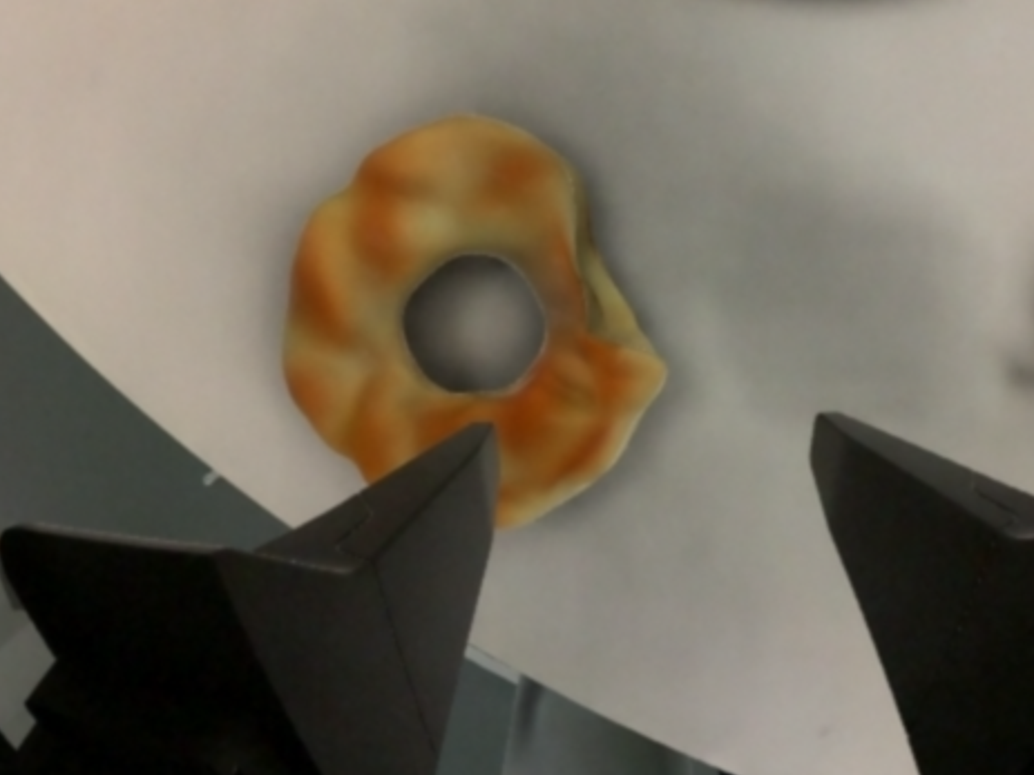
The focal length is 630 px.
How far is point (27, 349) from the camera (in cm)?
97.0
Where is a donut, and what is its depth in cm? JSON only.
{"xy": [441, 164], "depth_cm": 13.4}
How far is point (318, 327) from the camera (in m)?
0.14
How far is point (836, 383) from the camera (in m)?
0.17
